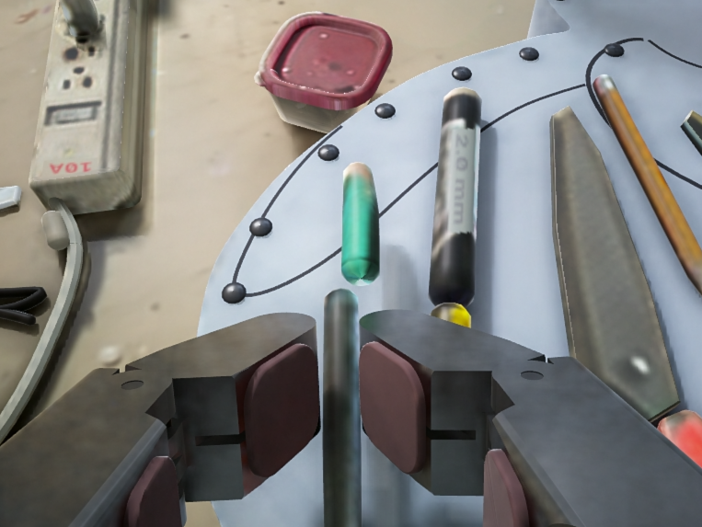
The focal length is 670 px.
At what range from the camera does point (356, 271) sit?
8.87 inches

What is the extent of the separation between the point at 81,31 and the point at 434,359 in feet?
1.250

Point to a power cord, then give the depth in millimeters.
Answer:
(10, 411), 329 millimeters

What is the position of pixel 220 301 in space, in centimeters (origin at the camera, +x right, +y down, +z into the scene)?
(-5.0, 1.4, 25.5)

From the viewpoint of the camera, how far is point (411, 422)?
0.161 metres

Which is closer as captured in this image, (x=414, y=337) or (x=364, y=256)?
(x=414, y=337)

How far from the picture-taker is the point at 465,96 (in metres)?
0.286

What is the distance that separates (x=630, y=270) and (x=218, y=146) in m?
0.273

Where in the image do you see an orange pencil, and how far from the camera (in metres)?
(688, 252), 0.250 metres

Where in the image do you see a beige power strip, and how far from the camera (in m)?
[82,132], 0.399 m

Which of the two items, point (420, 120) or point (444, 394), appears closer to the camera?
point (444, 394)

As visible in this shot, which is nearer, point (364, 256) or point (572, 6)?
point (364, 256)

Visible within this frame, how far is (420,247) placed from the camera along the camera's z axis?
265 mm

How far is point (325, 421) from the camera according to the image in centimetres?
19.9

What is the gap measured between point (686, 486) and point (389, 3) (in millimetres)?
459

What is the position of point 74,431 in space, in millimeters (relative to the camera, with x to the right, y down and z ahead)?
(-53, 32, 129)

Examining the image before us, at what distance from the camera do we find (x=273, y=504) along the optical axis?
21.4cm

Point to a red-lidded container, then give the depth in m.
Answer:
(334, 65), 0.405 m

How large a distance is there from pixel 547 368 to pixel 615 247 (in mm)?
121

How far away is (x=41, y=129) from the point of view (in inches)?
15.81

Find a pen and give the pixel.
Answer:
[342,359]

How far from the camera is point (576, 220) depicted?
262 mm
